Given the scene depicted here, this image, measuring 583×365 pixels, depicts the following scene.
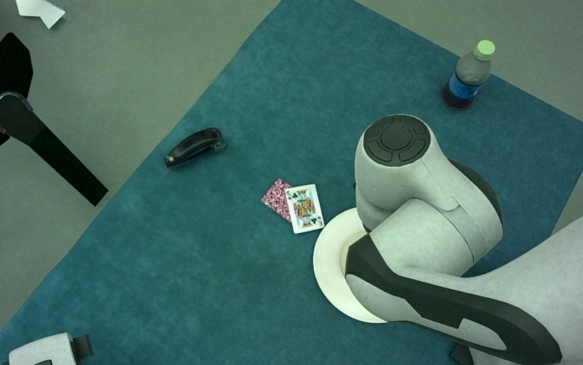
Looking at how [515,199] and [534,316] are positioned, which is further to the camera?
[515,199]

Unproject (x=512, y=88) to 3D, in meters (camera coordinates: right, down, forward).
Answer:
(0.444, -0.190, 1.054)

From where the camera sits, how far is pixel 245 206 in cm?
95.0

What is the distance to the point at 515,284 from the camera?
1.230 ft

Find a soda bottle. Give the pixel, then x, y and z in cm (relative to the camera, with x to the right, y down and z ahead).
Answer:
[467, 78], at (31.6, -18.5, 93.8)

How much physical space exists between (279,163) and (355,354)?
0.363 m

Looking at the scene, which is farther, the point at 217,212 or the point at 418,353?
the point at 217,212

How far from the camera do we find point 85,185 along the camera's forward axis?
1.608 metres

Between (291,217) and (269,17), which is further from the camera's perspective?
(269,17)

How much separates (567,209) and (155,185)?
4.574 ft

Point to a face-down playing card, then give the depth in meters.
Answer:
[275,194], 0.957 meters

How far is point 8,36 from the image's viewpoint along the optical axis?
1.435 meters

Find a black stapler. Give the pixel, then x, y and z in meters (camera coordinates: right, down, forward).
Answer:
(180, 154), at (-0.198, -0.051, 0.938)

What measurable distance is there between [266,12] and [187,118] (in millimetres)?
1122

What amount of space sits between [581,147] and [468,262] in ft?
2.042

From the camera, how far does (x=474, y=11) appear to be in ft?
6.634

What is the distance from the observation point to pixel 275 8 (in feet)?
3.663

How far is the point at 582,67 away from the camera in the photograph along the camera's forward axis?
1.937 m

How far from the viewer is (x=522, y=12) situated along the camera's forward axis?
202.5 centimetres

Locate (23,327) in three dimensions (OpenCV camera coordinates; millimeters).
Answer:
(-443, 238, 865)
